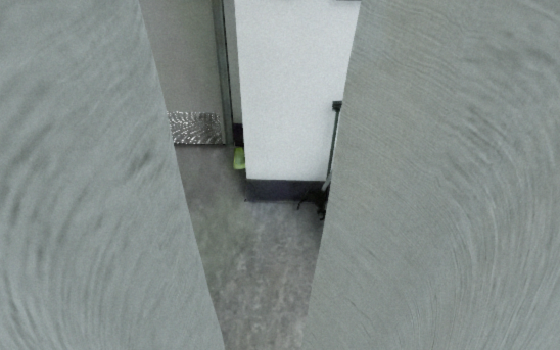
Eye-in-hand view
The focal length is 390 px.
camera to the surface at (291, 109) distance pls
[A] 231.8 cm
[B] 146.0 cm
=> B
How far is the surface at (402, 134) from me, looking through this camera?
[A] 8.0 cm
[B] 16.1 cm
=> B
Hey, which is nearer the camera, the surface at (77, 231) or the surface at (440, 67)?
[A] the surface at (440, 67)
[B] the surface at (77, 231)
=> B
Compute the depth of the surface at (229, 221) in camera coordinates.
[A] 176.9 cm
[B] 106.1 cm
=> A
What's the depth of the surface at (391, 238) in this frame?
[A] 5.8 cm
[B] 20.2 cm
[C] 10.9 cm
[D] 37.5 cm
=> B
what is distance of the surface at (380, 277) to the camera
[A] 22.8 cm
[B] 13.9 cm
=> A
